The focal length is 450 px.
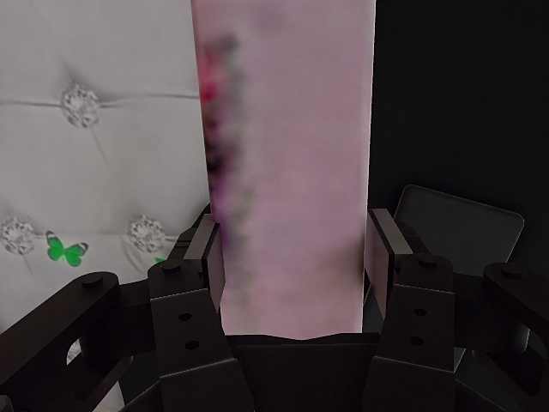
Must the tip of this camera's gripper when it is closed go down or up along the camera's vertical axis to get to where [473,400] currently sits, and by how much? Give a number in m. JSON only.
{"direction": "down", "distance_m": 0.019}

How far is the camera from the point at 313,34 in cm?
11.9

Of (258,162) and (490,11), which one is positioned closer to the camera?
(258,162)

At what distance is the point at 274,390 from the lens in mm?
75

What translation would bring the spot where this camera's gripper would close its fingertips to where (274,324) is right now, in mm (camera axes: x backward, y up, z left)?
(-1, -29, 8)

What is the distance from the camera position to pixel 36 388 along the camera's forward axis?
3.37 inches

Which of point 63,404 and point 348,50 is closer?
point 63,404

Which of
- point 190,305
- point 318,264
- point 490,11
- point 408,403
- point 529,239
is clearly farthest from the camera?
point 529,239

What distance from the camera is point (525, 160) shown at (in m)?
0.261

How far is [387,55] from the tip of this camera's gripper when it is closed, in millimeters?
152

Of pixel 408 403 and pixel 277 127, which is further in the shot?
pixel 277 127

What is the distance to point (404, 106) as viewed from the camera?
0.871 ft

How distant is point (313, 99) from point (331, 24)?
20 millimetres

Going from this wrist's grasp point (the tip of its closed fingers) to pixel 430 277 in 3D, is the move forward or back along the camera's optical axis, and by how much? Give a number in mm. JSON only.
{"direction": "back", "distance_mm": 49}

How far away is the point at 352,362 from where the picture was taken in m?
0.081

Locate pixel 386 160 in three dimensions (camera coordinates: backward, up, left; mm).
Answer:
(-278, 28, -69)

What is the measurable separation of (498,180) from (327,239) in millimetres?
174

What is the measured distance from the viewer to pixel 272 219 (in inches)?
5.56

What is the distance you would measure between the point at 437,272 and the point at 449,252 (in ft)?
0.595

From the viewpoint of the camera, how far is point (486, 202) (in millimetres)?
272

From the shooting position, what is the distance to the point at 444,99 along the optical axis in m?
0.261

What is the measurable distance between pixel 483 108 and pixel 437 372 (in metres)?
0.230

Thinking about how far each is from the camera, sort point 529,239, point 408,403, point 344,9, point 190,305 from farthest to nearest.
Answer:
point 529,239 > point 344,9 > point 190,305 > point 408,403

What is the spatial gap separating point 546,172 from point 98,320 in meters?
0.256

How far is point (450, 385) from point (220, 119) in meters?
0.095

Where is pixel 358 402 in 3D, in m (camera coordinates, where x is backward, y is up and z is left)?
(-0.072, -0.032, -0.014)

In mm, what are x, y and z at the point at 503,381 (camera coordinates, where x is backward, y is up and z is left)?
(-104, -41, -53)
